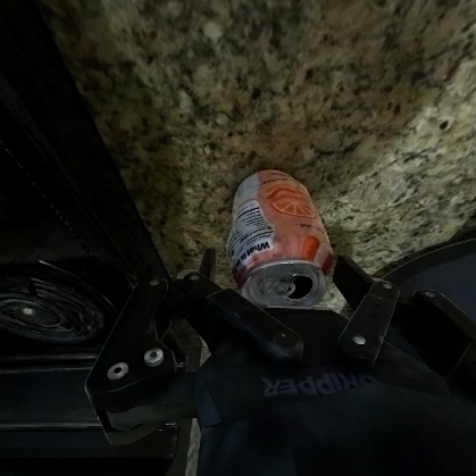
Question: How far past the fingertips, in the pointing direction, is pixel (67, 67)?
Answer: 5.0 cm

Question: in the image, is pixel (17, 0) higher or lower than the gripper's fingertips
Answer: higher

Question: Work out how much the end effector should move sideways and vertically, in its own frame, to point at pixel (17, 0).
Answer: 15.2 cm to the left, 14.8 cm up

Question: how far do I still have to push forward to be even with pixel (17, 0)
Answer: 3.1 cm

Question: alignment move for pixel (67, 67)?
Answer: 14.6 cm to the left, 12.3 cm up

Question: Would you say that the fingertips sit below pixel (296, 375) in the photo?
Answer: no

